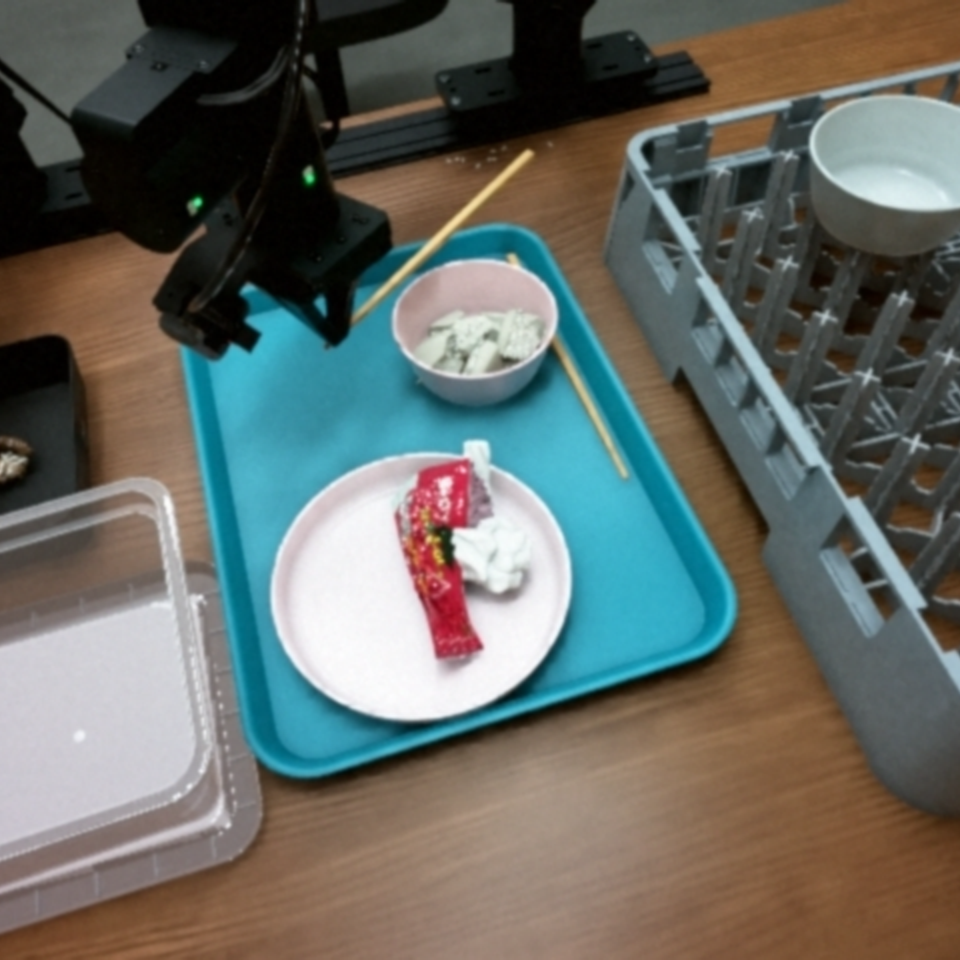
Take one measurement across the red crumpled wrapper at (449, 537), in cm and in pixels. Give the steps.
Actual size ≈ 12.4 cm
Endpoints: (432, 466), (478, 651)
Size in pixels = √((478 - 432)² + (651 - 466)²) = 191 px
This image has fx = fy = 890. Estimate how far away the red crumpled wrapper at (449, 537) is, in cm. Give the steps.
Depth = focal length × actual size / size in pixels = 890 × 12.4 / 191 = 57.8 cm
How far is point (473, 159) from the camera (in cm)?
82.6
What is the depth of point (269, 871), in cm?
48.0
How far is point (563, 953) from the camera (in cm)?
44.7
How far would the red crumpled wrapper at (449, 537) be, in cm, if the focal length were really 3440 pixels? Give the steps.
Depth = focal length × actual size / size in pixels = 3440 × 12.4 / 191 = 223.3 cm
